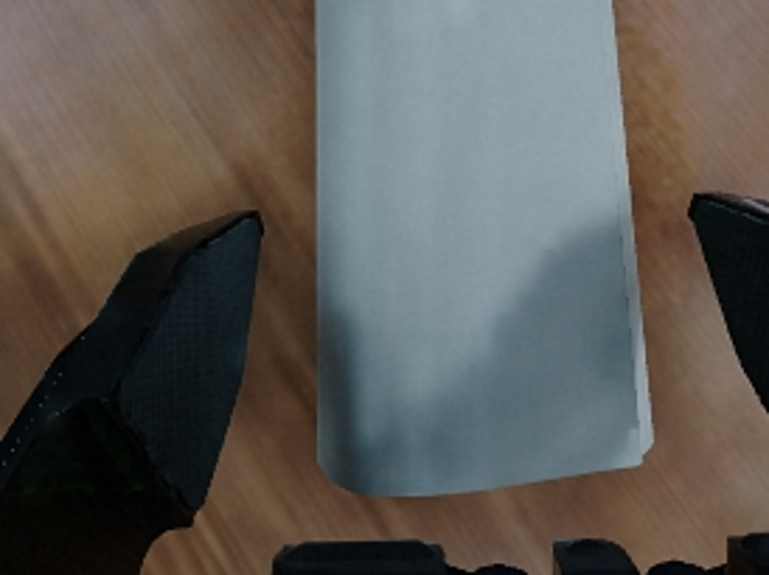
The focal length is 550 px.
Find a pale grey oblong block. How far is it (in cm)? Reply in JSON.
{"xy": [433, 279], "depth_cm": 8.7}
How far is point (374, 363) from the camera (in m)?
0.085
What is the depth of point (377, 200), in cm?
8.9
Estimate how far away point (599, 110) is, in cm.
10.5
